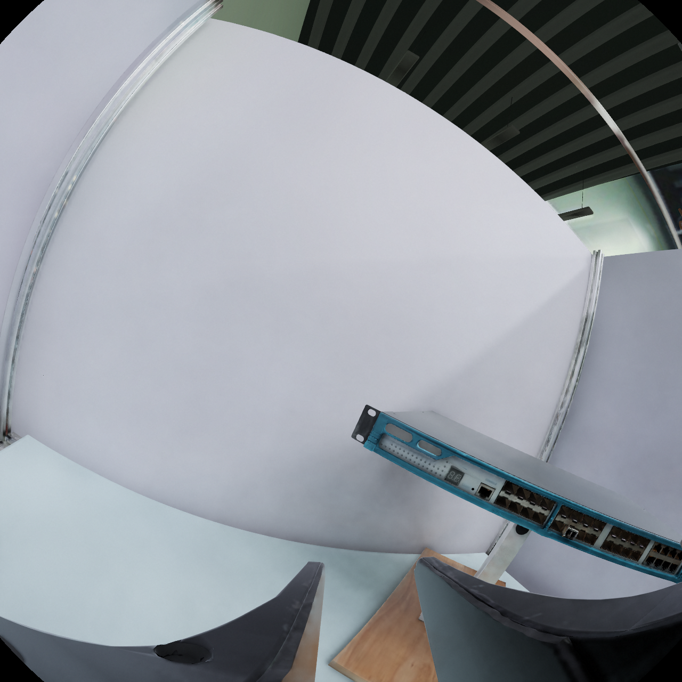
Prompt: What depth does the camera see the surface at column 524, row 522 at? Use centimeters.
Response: 22.7 cm

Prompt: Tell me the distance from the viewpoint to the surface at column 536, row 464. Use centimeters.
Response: 37.2 cm

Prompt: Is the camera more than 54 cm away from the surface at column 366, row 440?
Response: no

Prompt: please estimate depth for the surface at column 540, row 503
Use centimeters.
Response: 22.7 cm

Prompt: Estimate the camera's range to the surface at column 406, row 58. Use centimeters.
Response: 109.7 cm

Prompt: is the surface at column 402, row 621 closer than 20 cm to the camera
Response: no

